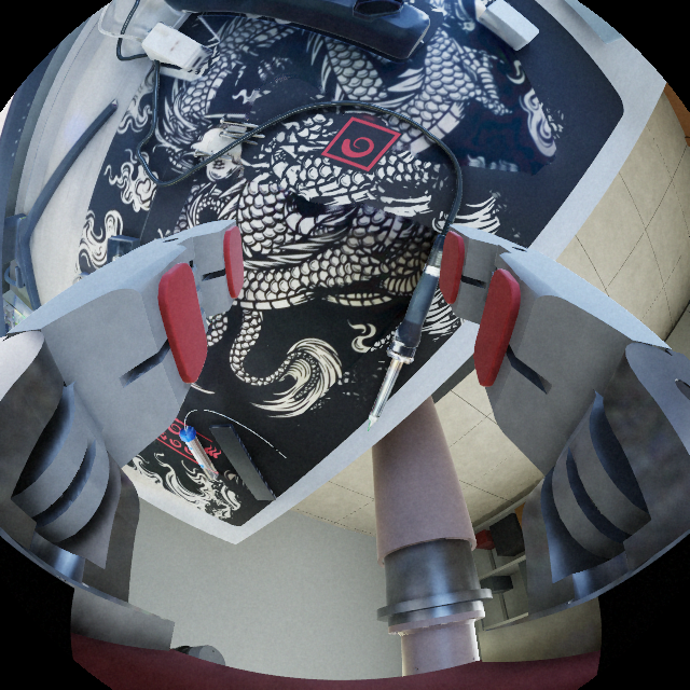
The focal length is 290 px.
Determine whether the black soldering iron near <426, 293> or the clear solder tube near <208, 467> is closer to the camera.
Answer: black soldering iron
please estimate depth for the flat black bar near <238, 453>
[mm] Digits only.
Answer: 340
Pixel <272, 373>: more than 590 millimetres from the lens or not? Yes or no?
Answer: no
